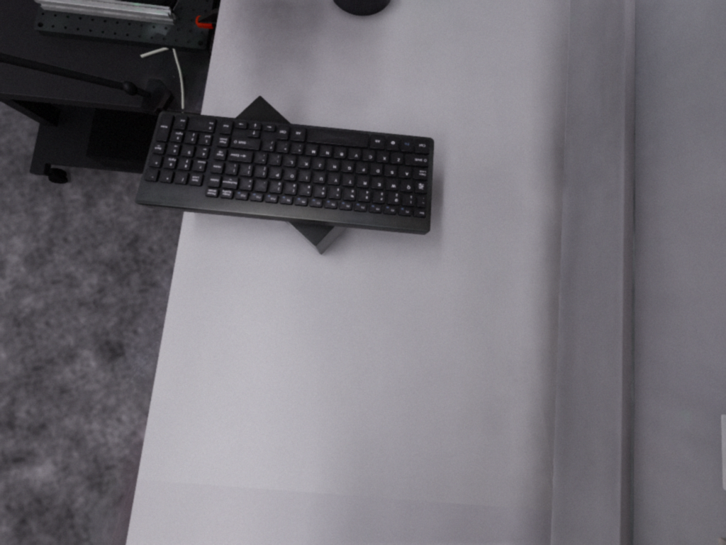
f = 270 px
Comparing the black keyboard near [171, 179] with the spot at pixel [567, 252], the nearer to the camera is the black keyboard near [171, 179].
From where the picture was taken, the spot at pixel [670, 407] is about 29 centimeters away.
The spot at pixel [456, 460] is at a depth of 41 centimeters.
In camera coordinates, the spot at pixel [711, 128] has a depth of 28 centimeters.
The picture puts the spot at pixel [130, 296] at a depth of 124 centimeters.
